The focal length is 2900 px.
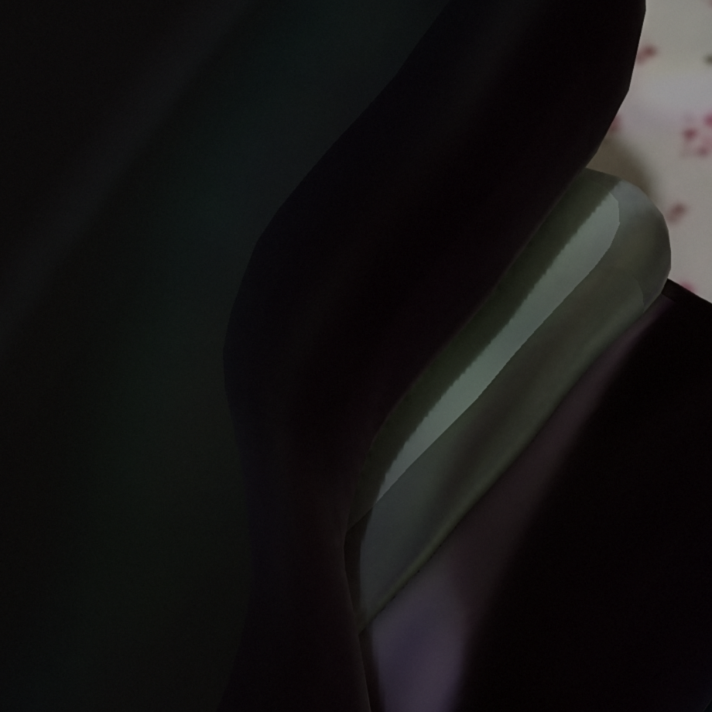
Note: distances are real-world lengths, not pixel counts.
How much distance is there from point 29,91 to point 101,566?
0.271 feet

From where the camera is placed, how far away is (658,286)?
57.6 cm

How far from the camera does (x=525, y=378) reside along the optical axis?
54.9 cm

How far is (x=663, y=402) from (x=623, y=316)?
0.020m

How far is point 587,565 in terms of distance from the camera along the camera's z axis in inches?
21.46

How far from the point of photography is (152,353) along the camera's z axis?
0.462 metres

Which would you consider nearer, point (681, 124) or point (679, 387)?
point (679, 387)

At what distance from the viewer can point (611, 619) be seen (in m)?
0.539

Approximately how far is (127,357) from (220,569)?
0.039 metres

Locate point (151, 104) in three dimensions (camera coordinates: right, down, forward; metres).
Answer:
(-0.034, -0.041, 0.477)

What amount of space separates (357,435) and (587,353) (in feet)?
0.264

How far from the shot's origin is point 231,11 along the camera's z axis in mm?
482

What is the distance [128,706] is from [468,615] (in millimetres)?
113

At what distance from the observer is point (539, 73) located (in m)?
0.499

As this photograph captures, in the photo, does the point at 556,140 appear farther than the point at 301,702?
Yes

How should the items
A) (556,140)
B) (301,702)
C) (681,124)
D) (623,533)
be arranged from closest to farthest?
(301,702) → (556,140) → (623,533) → (681,124)

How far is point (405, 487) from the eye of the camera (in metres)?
0.536

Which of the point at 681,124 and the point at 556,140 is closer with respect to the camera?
the point at 556,140

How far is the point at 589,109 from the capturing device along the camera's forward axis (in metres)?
0.519

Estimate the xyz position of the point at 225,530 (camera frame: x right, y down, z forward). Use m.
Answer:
(-0.020, 0.027, 0.449)

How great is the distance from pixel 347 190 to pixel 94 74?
0.152 feet

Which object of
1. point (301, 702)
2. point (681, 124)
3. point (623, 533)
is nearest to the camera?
point (301, 702)

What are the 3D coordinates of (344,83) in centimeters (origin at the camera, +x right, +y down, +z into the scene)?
(-0.2, -4.5, 47.5)
